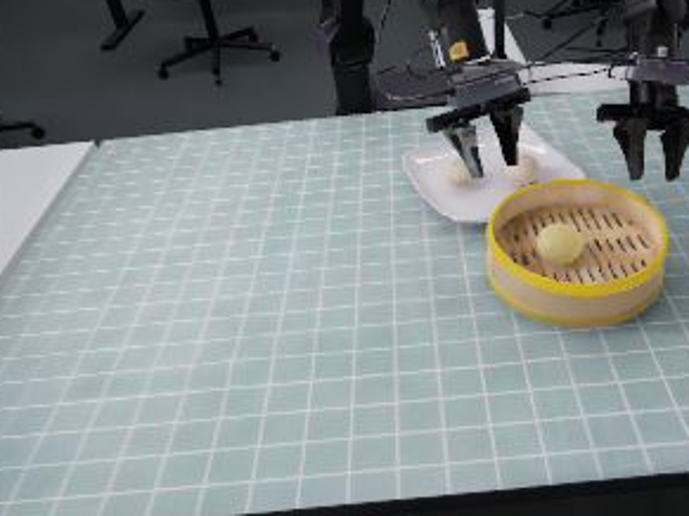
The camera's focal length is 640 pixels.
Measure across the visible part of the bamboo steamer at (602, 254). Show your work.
True size ≈ 20.6 cm
Edges: (488, 254), (667, 254)
Size in the image = 667 − 488 = 179 px
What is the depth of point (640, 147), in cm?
79.1
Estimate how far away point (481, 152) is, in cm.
107.4
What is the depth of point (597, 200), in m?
0.886
